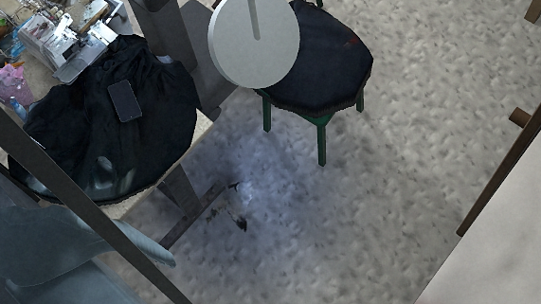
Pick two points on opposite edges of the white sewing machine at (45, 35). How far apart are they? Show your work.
Physical size ≈ 19.6 cm
Edges: (29, 19), (68, 58)
Size in pixels = √((68 − 29)² + (58 − 19)²) = 55 px
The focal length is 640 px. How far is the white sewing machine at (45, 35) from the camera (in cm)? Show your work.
Depth = focal length × physical size / size in pixels = 640 × 19.6 / 55 = 228.1 cm
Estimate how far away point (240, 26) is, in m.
1.483
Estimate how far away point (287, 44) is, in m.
1.558
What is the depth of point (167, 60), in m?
2.547
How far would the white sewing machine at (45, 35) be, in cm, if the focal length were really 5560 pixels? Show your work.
Depth = focal length × physical size / size in pixels = 5560 × 19.6 / 55 = 1981.4 cm
